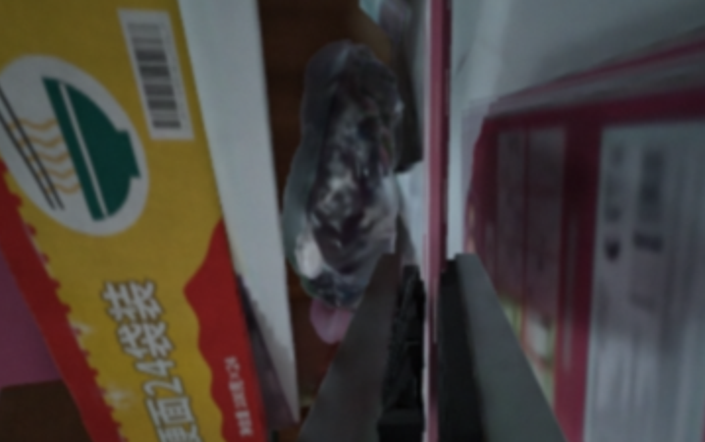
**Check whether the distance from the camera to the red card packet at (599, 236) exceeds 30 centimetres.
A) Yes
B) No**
B)

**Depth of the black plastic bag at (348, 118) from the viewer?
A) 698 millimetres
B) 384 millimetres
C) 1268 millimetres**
B)

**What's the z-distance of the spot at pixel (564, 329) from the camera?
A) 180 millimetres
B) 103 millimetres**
A)

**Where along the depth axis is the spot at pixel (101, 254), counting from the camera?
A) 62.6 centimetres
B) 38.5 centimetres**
B)

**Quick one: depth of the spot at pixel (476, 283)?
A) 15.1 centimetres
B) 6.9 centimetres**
B)

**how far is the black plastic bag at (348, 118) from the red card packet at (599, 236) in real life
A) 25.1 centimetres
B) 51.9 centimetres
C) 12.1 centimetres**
A)

